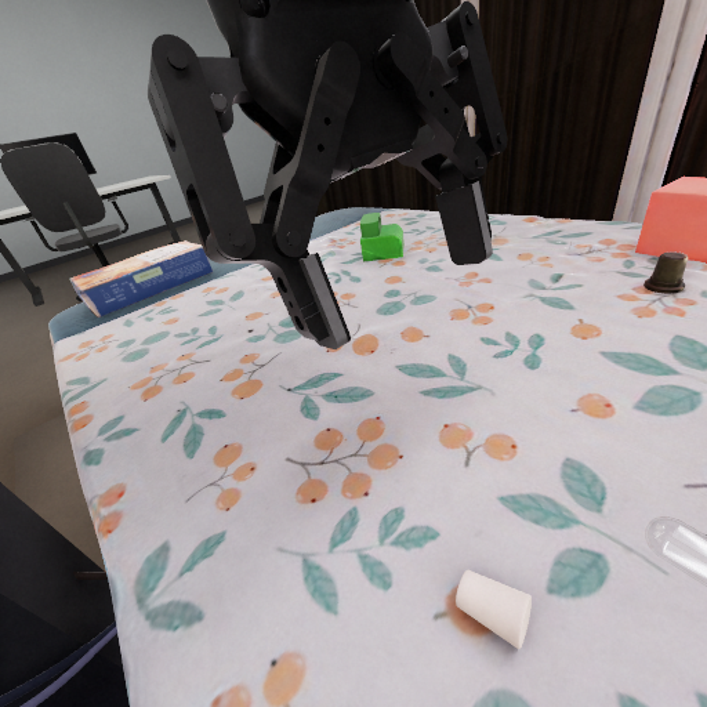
Prompt: Of the glass tube seen at (677, 537) and the point at (122, 394), which lies nearer to the camera? Reply in plain English.
Response: The glass tube seen at (677, 537).

Prompt: Relative to the camera, is the small dark flanged cylinder seen at (671, 264) nearer than the point at (187, 256)? (Y/N)
Response: Y

Prompt: Verify: the green toy brick seen at (380, 238) has smaller depth from the camera than the small white tapered cylinder seen at (477, 593). (Y/N)
Response: N

Prompt: In terms of distance from the camera, does the point at (461, 590) exceed the point at (617, 236)? (Y/N)
Response: N

